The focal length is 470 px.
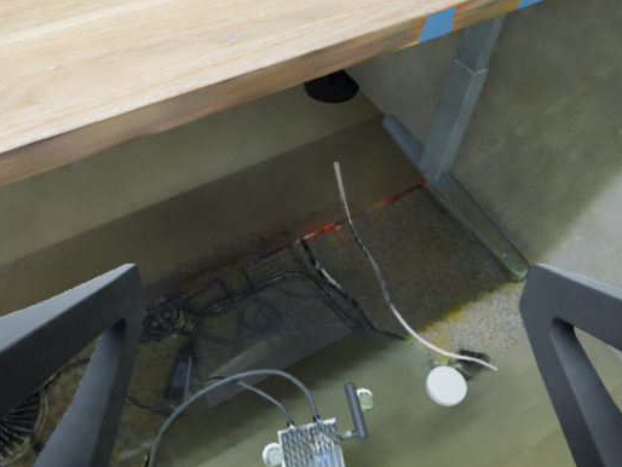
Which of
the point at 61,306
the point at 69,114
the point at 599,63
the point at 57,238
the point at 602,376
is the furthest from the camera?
the point at 57,238

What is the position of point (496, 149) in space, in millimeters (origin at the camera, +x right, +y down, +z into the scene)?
(470, -212, 1241)

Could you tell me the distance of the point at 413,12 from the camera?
360mm

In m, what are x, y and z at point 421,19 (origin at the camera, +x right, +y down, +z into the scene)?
(0.082, -0.158, 0.363)

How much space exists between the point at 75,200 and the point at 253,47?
122.6 centimetres

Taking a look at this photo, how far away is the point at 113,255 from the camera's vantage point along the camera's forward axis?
125.3 cm

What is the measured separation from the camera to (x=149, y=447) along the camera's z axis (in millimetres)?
968

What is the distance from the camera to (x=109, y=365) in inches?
4.09

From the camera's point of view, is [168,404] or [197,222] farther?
[197,222]

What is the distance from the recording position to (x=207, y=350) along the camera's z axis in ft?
3.613

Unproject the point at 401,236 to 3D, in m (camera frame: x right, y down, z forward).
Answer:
(0.248, 0.010, 1.328)

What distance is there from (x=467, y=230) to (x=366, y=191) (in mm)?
306

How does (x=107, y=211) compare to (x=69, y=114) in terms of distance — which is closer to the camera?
(x=69, y=114)

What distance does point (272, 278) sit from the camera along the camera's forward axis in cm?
122.1

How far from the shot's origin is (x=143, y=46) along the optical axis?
0.325 metres

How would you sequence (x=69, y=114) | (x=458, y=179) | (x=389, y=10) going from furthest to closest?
(x=458, y=179) > (x=389, y=10) > (x=69, y=114)

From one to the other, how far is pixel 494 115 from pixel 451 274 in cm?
40.9

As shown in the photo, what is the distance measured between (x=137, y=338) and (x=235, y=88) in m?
0.235

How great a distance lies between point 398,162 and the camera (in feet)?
4.924

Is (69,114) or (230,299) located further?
(230,299)

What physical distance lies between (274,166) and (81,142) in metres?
1.200

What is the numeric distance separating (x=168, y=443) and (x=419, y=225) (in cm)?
85.1

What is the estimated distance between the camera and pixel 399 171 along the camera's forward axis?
147.9 cm
